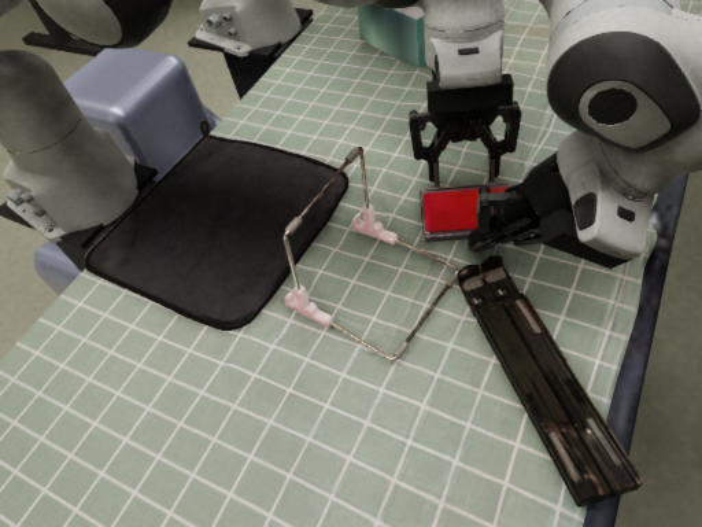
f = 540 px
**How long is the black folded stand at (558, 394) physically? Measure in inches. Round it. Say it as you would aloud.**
eleven inches

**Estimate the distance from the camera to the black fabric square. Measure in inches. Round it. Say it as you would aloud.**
thirty inches

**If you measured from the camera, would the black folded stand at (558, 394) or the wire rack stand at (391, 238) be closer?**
the black folded stand

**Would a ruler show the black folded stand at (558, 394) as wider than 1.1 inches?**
yes

